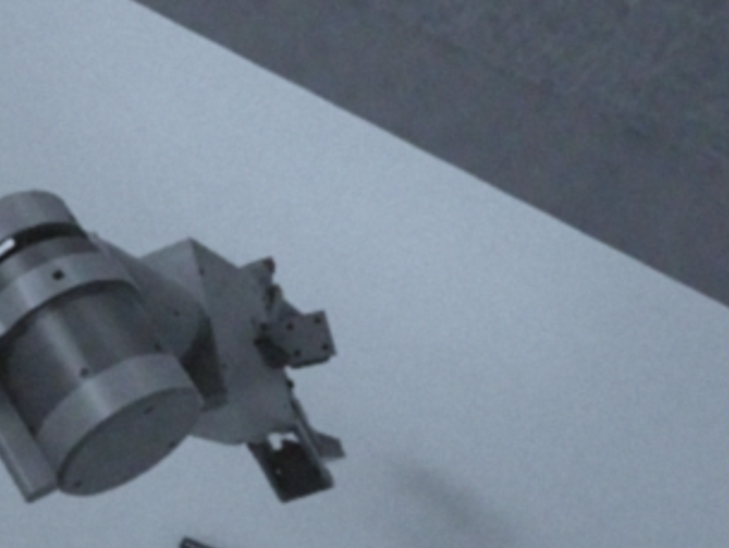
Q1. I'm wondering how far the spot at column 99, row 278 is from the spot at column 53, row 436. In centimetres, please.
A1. Roughly 5.8 centimeters in a straight line.

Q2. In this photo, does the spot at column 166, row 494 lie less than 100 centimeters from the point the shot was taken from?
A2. Yes

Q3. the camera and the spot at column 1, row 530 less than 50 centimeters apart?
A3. No

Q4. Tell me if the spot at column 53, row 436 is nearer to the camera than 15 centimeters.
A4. No

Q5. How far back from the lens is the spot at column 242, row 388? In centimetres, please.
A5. It's 55.1 centimeters away.

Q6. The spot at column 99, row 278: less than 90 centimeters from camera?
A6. Yes

